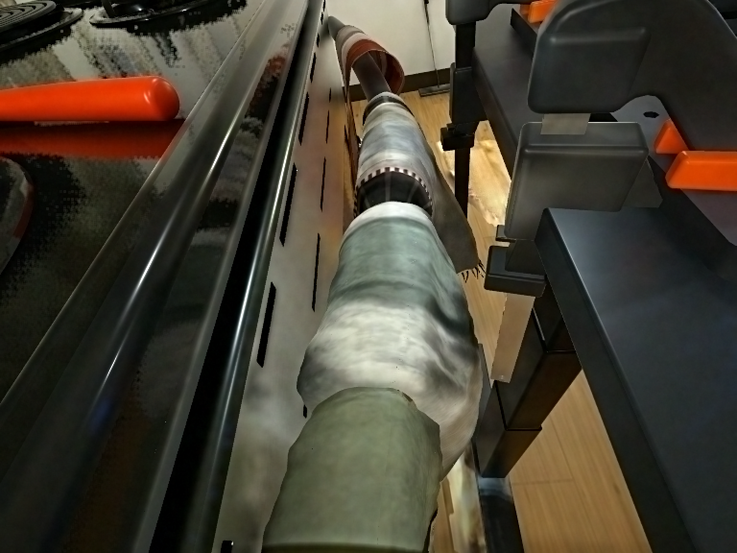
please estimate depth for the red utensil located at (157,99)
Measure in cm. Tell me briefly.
The red utensil located at (157,99) is at a depth of 14.6 cm.
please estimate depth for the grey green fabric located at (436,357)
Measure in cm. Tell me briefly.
The grey green fabric located at (436,357) is at a depth of 13.7 cm.
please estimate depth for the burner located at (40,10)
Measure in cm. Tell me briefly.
The burner located at (40,10) is at a depth of 37.5 cm.
